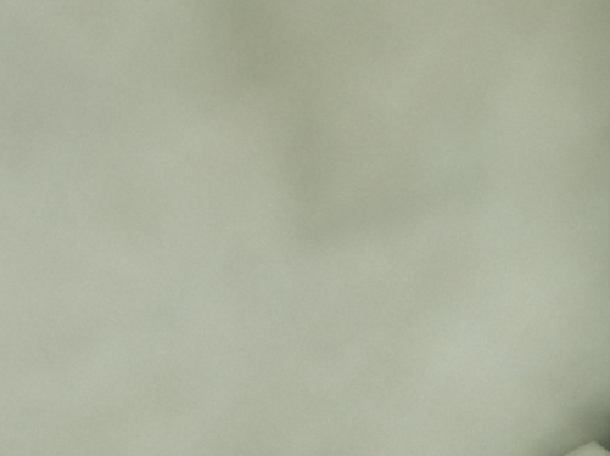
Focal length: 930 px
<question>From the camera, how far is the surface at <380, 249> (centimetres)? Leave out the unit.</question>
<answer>35.0</answer>
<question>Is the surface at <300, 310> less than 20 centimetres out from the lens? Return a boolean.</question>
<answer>false</answer>
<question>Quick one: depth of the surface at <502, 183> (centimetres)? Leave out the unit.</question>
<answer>36.9</answer>
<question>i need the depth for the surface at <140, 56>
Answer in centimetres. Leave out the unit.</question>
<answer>28.1</answer>
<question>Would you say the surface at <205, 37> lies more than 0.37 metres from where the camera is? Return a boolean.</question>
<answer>false</answer>
